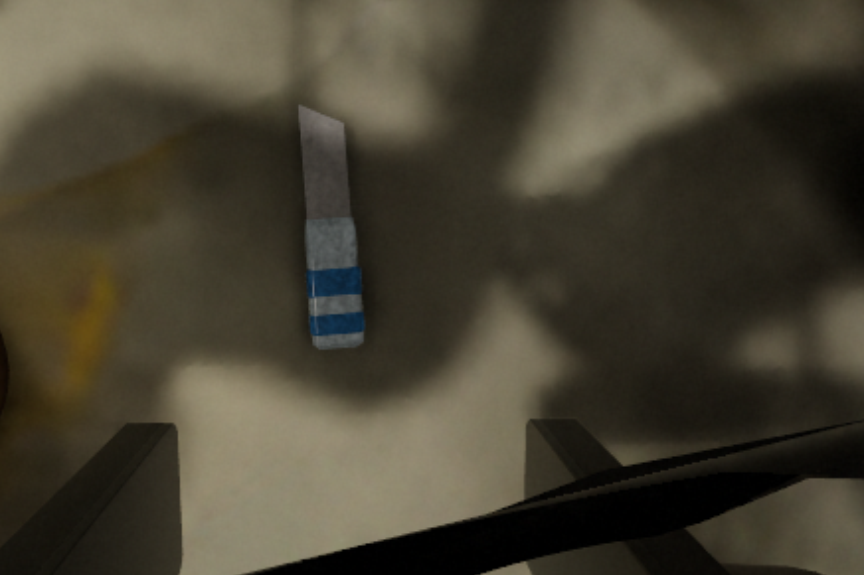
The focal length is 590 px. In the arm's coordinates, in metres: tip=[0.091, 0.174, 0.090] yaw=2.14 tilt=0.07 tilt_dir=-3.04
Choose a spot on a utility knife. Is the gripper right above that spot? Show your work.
Utility knife: pixel (327, 230)
Spot straight below the gripper: (339, 327)
Offset right in the picture ~ -0.006 m
Offset up in the picture ~ 0.039 m
Picture right, in the arm's axes = (cos(yaw), sin(yaw)) = (cos(2.14), sin(2.14)) = (-0.539, 0.842)
Picture up, in the arm's axes = (-sin(yaw), cos(yaw)) = (-0.842, -0.539)
Move = offset right * picture right + offset up * picture up = -0.006 * (-0.539, 0.842) + 0.039 * (-0.842, -0.539) = (-0.030, -0.026) m
Target = tip + move = (0.091, 0.174) + (-0.030, -0.026) = (0.061, 0.148) m
Length of the move = sqrt((-0.030)**2 + (-0.026)**2) = 0.040 m
Lined up (within 0.02 m)? 0.040 >= 0.02, so no
